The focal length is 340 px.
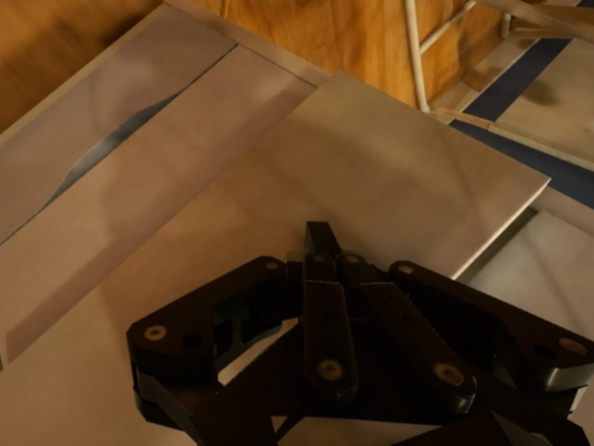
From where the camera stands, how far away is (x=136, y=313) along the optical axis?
0.619ft

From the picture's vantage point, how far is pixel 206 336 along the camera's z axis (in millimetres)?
84

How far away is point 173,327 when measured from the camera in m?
0.086

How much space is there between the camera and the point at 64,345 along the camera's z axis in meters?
0.190

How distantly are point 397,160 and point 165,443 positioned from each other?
0.612ft

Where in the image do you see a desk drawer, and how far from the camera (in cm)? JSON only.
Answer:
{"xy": [86, 106], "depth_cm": 35.1}

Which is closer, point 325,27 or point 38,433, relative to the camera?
point 38,433

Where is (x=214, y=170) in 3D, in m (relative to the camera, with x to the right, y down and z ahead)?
(-0.067, -0.042, 0.266)

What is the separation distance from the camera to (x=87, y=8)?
14.79 inches

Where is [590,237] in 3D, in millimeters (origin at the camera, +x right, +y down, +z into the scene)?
(142, 7, 178)

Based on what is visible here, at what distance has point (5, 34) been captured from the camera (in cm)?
33.9

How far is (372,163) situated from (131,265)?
0.522 ft

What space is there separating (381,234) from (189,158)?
17.9 centimetres

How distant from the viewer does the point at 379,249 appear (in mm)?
174

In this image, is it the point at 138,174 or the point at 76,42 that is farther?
the point at 76,42

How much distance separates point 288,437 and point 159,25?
453 millimetres

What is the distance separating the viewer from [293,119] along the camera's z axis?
22.6cm

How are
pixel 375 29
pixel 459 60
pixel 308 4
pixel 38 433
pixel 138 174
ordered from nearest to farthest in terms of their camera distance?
pixel 38 433, pixel 138 174, pixel 308 4, pixel 375 29, pixel 459 60
